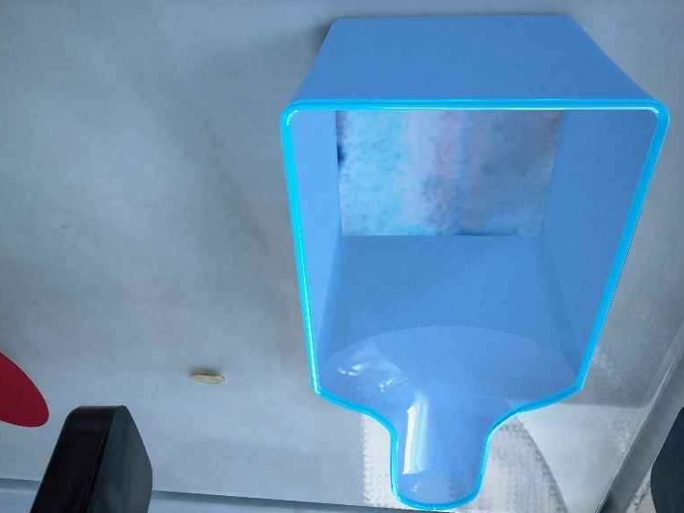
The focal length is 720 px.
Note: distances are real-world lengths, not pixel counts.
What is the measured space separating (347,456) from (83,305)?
111mm

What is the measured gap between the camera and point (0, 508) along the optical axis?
1.066ft

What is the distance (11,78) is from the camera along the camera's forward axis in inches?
6.31

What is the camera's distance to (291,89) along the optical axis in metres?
0.156

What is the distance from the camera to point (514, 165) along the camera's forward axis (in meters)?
0.159

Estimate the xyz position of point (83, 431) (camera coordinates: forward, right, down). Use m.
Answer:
(0.096, -0.034, 0.023)

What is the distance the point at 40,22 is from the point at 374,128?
0.235 ft

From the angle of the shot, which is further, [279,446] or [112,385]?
[279,446]

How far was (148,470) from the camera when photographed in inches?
4.37

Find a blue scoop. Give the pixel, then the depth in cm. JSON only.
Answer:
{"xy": [370, 166], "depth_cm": 16.3}

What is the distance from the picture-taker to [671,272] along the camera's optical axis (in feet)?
0.618

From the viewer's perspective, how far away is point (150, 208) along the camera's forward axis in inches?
7.22

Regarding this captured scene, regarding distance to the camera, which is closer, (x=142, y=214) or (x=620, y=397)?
(x=142, y=214)

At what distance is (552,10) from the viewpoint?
0.458ft

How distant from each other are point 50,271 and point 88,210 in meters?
0.029

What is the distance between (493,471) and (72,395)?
0.153 meters

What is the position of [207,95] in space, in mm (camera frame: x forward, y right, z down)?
(158, -29, -35)

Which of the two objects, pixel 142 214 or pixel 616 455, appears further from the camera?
pixel 616 455
